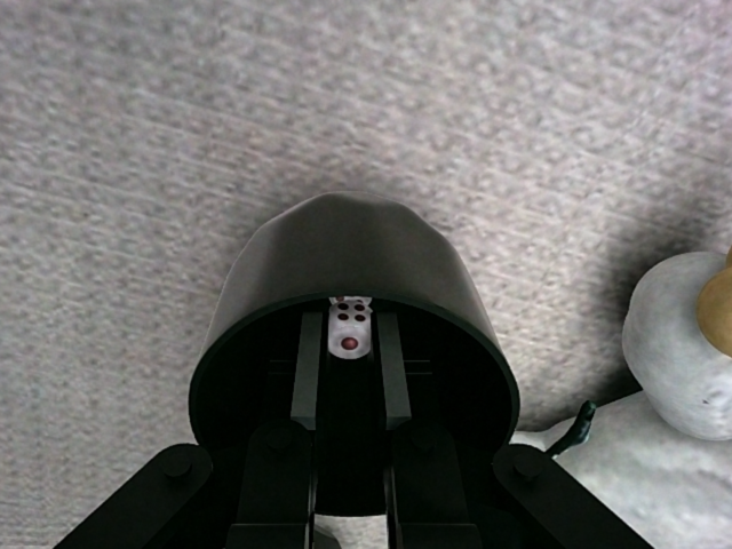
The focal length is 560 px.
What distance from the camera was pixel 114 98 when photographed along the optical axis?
15.2 centimetres

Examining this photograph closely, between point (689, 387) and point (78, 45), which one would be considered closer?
point (78, 45)

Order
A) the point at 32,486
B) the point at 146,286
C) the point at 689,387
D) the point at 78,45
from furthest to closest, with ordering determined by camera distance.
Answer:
the point at 32,486 → the point at 146,286 → the point at 689,387 → the point at 78,45

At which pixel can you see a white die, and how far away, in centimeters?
(350, 331), 13.7 centimeters

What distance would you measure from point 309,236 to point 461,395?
64mm

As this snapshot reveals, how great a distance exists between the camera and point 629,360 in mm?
181

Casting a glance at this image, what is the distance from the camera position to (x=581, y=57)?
5.94 inches

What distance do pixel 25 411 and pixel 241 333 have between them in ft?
0.400

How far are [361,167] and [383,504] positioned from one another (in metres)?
0.095

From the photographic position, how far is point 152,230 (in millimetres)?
175

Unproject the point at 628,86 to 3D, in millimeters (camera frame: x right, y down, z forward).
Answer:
(71, -51, 156)

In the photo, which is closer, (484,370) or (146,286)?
(484,370)

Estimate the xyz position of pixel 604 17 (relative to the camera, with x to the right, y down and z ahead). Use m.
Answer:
(0.060, -0.065, 0.145)

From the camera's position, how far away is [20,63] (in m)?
0.145

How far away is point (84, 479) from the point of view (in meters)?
0.245

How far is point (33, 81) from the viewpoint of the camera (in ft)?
0.486

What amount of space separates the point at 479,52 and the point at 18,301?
0.554 feet

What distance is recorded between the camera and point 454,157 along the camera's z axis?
0.542 feet
